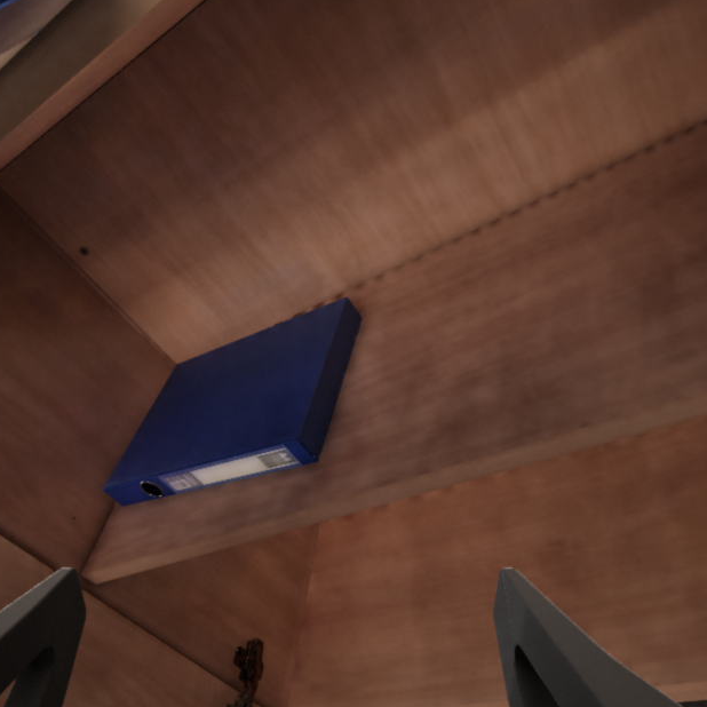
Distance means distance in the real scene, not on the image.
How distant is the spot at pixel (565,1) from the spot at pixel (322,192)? 33.4 cm
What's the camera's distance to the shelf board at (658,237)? 58.3 cm
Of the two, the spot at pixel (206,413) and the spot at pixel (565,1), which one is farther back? The spot at pixel (206,413)
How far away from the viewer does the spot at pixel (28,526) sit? 68.8 cm
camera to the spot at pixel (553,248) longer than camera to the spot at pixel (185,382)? Nope
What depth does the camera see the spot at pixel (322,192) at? 78.2 cm
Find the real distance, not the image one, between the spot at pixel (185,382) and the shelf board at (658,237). 61.2 cm
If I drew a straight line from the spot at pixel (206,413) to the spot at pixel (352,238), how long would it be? 30.1 cm
